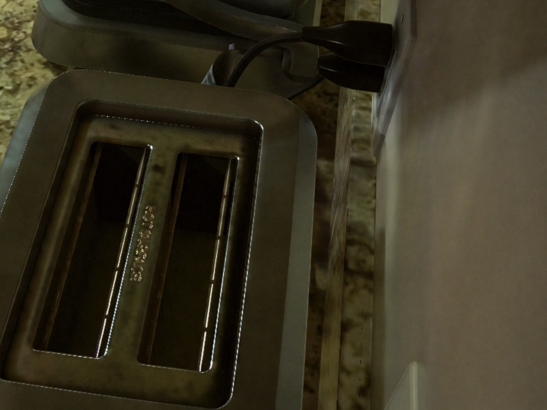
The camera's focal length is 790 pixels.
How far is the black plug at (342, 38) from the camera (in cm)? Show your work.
Actual size ~ 6.3 cm
Endpoints: (301, 33), (392, 45)
Apparent size = sqrt((392 - 301)**2 + (45 - 33)**2) = 92 px
Depth = focal length * actual size / apparent size = 790 * 6.3 / 92 = 54.1 cm
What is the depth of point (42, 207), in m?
0.45
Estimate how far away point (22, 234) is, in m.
0.43
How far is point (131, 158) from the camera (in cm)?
51.5
